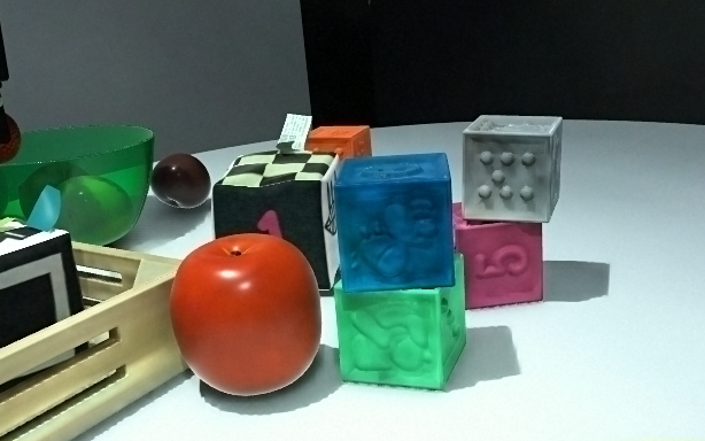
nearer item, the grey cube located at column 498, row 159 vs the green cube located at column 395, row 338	the green cube
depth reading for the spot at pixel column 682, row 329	0.42 m
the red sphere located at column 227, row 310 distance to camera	0.36 m
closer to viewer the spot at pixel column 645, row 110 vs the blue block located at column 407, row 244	the blue block located at column 407, row 244
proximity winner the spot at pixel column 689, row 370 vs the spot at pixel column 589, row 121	the spot at pixel column 689, row 370
